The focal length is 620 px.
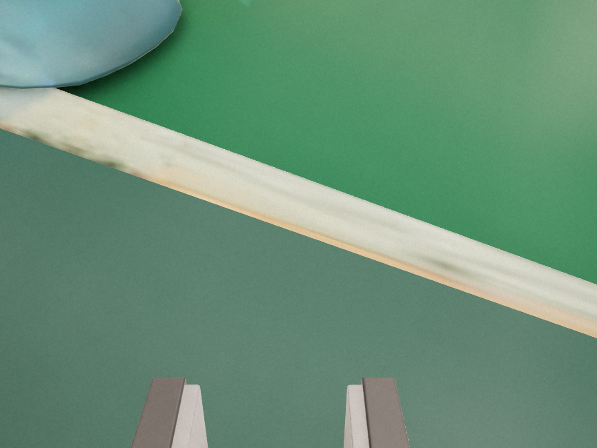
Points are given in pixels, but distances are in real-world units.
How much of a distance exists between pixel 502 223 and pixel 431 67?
0.442 feet

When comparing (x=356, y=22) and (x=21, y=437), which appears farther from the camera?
(x=356, y=22)

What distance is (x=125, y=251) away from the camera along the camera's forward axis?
30.1 cm

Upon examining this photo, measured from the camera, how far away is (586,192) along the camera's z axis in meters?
0.438

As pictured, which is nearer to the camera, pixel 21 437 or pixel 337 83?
pixel 21 437

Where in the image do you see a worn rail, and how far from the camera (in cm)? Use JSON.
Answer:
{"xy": [569, 306], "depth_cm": 36.3}

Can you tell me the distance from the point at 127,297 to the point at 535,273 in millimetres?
234

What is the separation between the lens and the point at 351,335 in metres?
0.312

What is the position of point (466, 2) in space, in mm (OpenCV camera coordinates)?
(139, -183, 520)

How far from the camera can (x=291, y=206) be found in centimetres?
34.4

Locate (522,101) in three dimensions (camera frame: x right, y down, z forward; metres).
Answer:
(0.169, -0.092, 0.471)

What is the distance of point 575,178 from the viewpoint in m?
0.442

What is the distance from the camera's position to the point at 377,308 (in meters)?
0.325

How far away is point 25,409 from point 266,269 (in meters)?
0.127

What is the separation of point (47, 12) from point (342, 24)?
20.7 cm

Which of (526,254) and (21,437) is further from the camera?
(526,254)

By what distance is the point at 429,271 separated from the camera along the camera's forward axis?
348 millimetres

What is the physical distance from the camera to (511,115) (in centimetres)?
45.8
